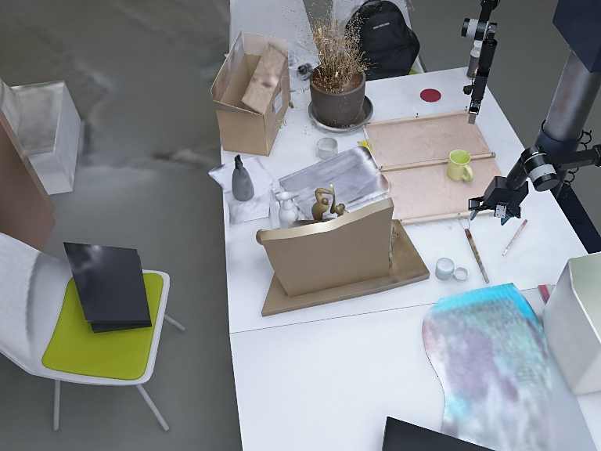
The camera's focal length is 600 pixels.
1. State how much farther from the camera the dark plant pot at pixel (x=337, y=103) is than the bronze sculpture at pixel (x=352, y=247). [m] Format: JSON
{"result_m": 0.5}
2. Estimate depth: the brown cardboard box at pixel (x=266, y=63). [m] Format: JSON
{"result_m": 2.4}
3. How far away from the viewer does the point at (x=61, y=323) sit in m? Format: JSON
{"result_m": 2.3}
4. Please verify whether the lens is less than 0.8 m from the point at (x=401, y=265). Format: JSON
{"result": false}
